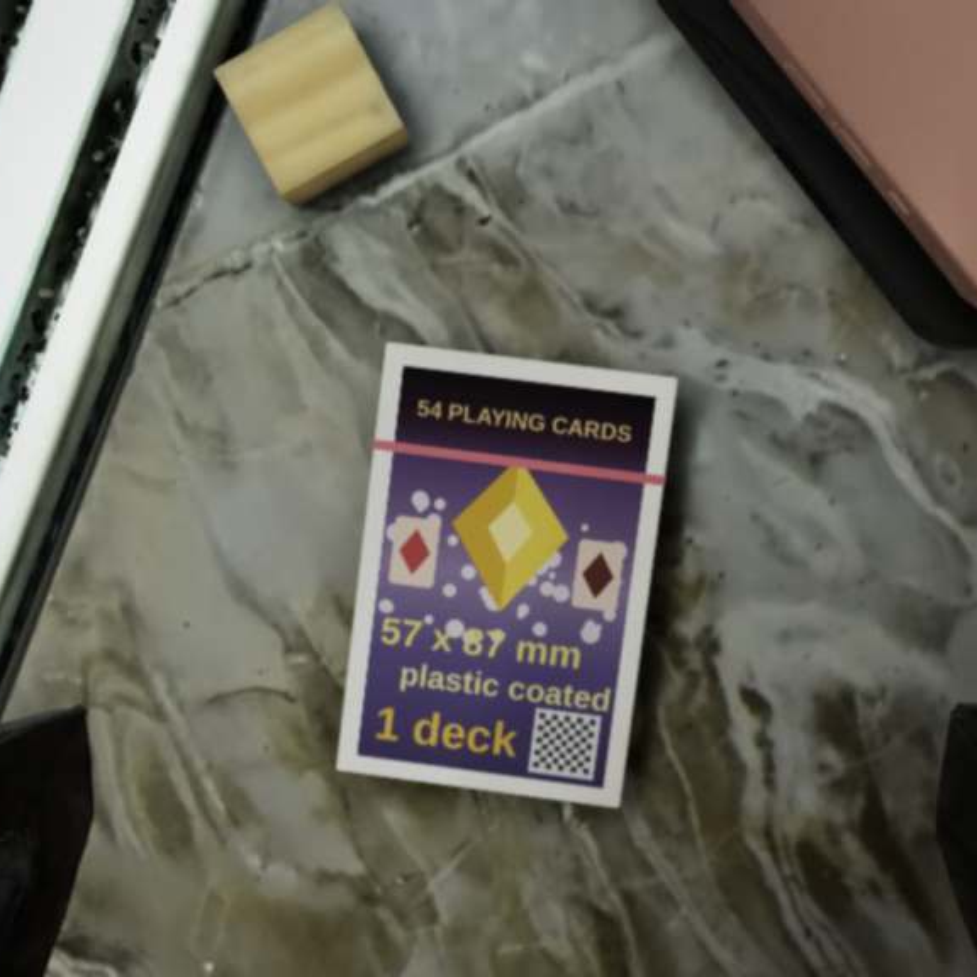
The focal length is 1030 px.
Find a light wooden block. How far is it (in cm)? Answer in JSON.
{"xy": [301, 87], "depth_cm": 21.4}
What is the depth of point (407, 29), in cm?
22.7
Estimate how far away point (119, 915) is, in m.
0.241
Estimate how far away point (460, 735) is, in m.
0.214
